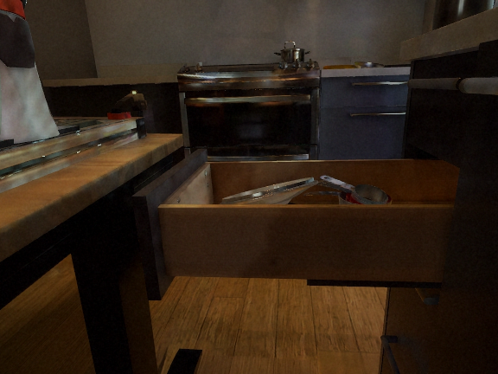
* **real width of the oven door near (256, 120):** 0.289 metres
* **length (the oven door near (256, 120)):** 0.730 metres
* **the measuring cup near (369, 193) distance to camera:** 0.583 metres
* **d(the measuring cup near (369, 193), the oven door near (256, 120)):** 1.217 metres
